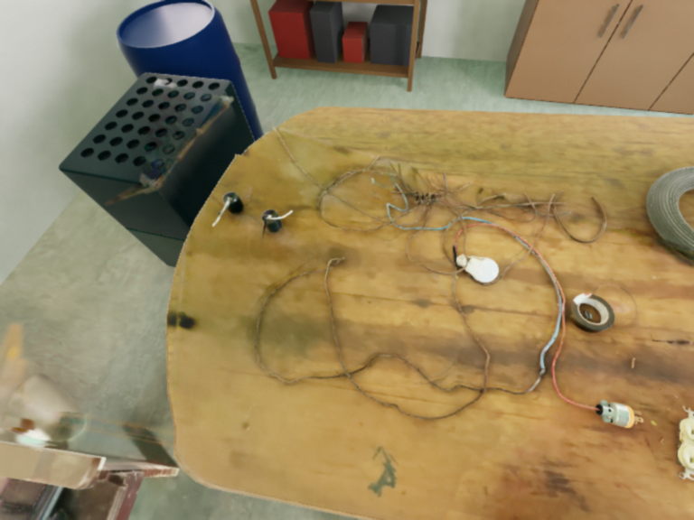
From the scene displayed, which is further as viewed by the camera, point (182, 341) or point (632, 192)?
point (632, 192)

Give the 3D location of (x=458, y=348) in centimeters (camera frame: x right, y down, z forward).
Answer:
(19.4, 15.3, 58.1)

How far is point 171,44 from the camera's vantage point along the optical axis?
1.355 metres

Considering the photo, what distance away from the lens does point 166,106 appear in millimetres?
1286

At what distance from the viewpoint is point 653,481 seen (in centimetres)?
46.9

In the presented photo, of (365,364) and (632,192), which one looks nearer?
(365,364)

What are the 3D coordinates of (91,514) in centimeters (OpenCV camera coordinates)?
(-68.2, 67.9, 89.1)

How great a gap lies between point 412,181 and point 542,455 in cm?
56.8

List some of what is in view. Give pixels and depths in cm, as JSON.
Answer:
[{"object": "white light bulb", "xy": [481, 269], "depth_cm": 60.6}, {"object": "small black cylinder", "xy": [272, 224], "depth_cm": 70.5}]

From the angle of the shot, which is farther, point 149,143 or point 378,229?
point 149,143

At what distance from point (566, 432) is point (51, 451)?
1.087 meters

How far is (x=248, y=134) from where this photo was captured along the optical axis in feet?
4.852

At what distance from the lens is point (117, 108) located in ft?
4.178

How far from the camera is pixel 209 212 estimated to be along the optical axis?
2.548 feet

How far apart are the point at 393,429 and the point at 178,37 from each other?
1699mm

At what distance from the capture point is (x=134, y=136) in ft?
3.880

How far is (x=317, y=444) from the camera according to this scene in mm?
524

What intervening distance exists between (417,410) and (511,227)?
1.366 ft
